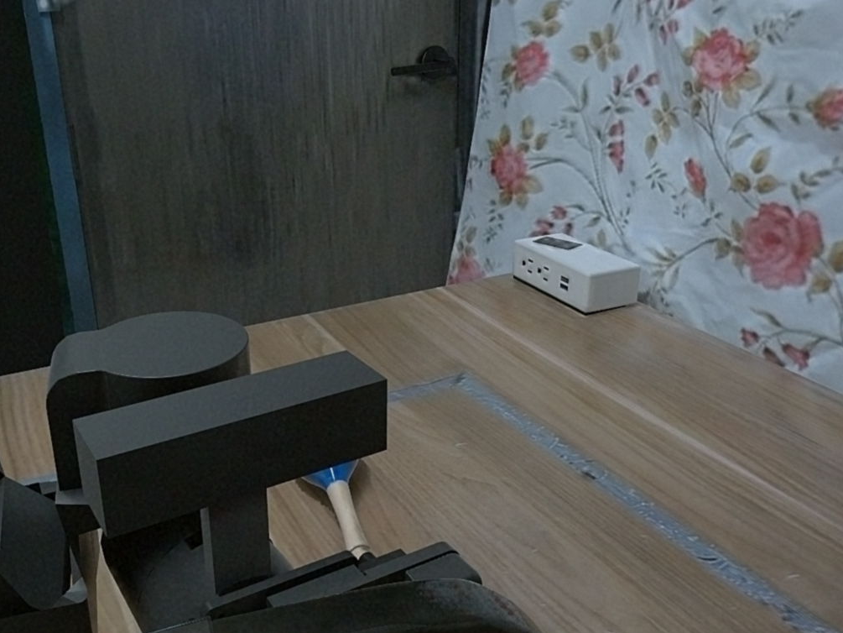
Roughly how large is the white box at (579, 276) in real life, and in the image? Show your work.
True size ≈ 15.5 cm
Edge pixels: (513, 249), (636, 300)
Apparent size = √((636 - 513)² + (300 - 249)²) = 133 px
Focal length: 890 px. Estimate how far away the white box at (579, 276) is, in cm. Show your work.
Distance from the camera = focal length × true size / apparent size = 890 × 15.5 / 133 = 103.7 cm
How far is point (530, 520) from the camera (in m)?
0.625
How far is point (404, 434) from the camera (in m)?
0.741
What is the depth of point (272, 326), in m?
0.961
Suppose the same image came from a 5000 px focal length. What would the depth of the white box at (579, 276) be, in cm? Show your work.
Distance from the camera = focal length × true size / apparent size = 5000 × 15.5 / 133 = 582.7 cm
